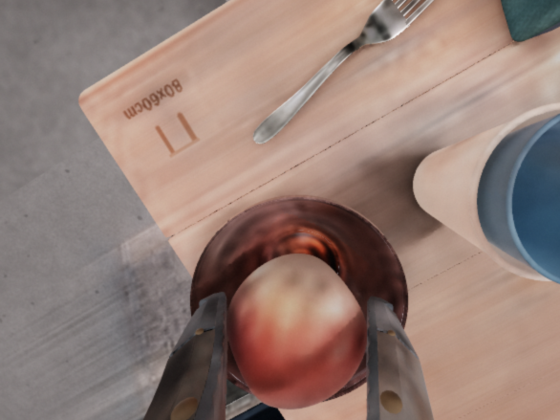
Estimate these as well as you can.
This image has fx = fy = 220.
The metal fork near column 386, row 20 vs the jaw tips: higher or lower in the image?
higher
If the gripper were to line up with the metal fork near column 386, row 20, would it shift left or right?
right
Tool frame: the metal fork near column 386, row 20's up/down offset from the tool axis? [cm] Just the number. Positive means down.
-21.3
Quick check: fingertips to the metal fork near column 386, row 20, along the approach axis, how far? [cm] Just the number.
5.7
